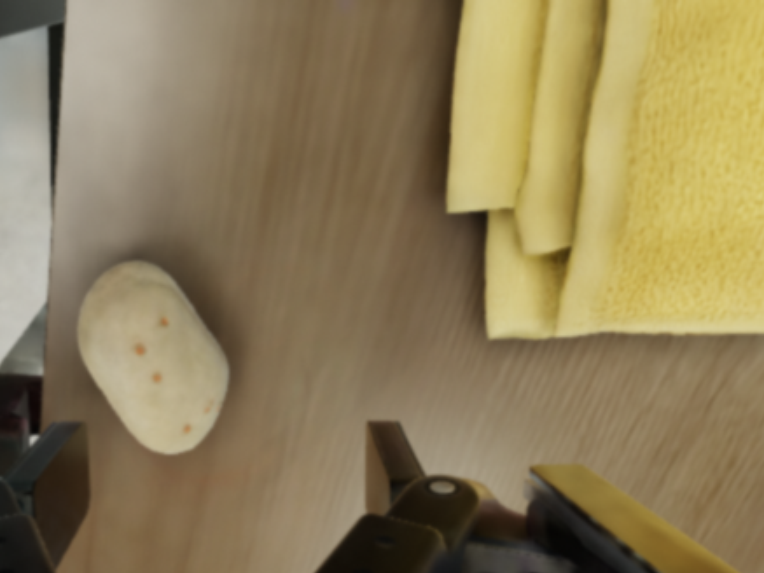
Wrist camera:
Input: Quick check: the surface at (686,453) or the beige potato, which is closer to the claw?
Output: The beige potato.
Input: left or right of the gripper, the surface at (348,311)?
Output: Right.
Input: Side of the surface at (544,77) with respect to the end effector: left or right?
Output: Right.
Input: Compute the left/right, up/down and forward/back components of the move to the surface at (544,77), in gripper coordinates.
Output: 8.2 cm to the right, 9.0 cm up, 3.7 cm forward.
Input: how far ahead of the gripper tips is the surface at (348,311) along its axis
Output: 6.9 cm.
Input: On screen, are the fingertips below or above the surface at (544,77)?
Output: Below.
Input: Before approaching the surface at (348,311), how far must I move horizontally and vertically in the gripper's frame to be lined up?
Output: 3.5 cm to the right, 2.1 cm up.
